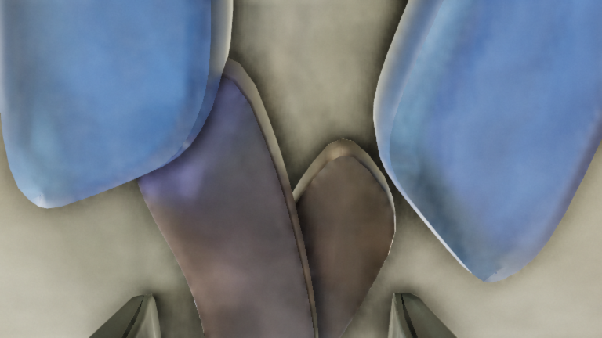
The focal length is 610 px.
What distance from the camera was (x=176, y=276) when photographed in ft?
0.32

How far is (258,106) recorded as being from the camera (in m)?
0.07

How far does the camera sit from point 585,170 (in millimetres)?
70

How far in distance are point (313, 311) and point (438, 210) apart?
0.03 meters

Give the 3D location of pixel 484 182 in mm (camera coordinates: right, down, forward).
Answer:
(21, 2, 70)

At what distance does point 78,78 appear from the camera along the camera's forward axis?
2.55 inches

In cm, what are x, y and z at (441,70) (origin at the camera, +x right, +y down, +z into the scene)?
(1.5, -1.0, 6.3)

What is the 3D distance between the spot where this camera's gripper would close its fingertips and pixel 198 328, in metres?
0.01

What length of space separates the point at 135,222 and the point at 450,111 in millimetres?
52

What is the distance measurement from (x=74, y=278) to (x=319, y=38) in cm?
5.7

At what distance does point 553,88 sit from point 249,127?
0.03m

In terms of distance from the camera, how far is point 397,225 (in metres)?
0.09

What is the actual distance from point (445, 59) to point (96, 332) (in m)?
0.06

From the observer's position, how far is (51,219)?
0.306 ft

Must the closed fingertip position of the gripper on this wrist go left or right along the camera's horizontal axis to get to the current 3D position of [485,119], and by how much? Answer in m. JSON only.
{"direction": "right", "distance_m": 0.025}

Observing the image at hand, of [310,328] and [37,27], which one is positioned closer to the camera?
[37,27]

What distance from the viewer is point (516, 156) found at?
6.8 centimetres

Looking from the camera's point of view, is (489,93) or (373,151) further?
(373,151)

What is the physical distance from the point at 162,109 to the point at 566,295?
0.234 feet

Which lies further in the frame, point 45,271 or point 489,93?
point 45,271

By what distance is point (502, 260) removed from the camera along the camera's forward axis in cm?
7.6

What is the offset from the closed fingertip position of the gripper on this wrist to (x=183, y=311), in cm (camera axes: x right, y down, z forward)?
(-1.5, -0.2, 0.2)

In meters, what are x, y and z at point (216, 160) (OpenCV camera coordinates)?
(-0.010, -0.001, 0.074)

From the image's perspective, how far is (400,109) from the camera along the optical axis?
6.7cm
